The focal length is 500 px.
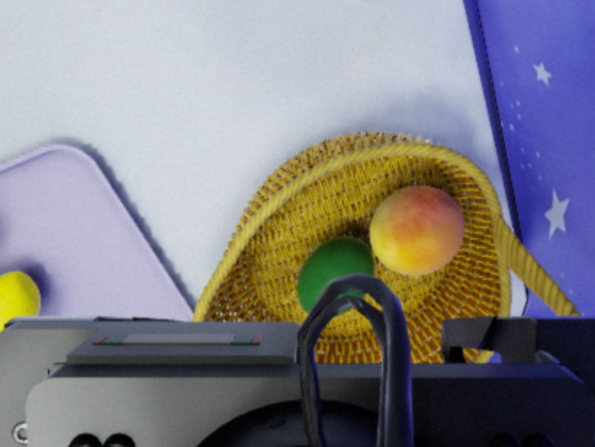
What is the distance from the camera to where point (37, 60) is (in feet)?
1.182

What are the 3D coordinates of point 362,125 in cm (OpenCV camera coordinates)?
(5.3, -8.1, 40.7)

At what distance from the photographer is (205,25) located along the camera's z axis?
1.182 ft

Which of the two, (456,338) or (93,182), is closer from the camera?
(456,338)

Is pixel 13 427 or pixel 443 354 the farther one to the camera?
pixel 443 354

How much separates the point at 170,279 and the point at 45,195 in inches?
4.66

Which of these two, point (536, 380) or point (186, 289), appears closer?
point (536, 380)

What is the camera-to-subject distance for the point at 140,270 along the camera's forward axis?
0.445 metres

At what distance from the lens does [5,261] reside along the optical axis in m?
0.427

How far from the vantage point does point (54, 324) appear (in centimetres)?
11.7

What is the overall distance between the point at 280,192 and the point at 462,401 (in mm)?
261

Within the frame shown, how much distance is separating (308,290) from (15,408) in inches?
11.55

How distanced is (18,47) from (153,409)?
0.349 m

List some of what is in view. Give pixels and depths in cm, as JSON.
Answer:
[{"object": "peach", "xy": [401, 244], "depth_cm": 37.2}]

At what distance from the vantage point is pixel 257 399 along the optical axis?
92mm

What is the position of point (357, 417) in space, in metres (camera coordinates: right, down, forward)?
(0.010, 0.033, 0.087)

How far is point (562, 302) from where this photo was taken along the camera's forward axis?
30.4cm

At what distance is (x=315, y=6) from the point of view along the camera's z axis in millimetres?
361
